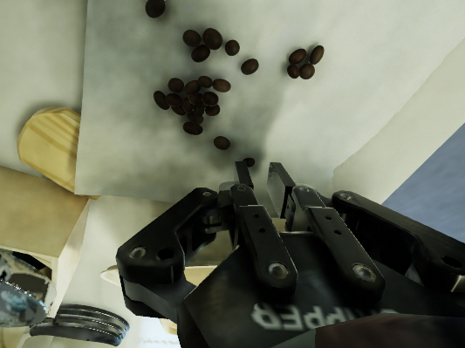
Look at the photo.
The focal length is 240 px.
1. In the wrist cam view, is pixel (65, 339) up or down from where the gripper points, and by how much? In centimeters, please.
29.3 centimeters down
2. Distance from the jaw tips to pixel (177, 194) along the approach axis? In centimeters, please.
~1.5 centimeters
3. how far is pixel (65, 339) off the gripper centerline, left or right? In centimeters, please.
23.6 centimeters left
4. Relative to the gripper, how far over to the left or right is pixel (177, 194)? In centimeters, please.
5.8 centimeters left
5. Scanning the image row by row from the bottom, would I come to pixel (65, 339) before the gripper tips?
yes
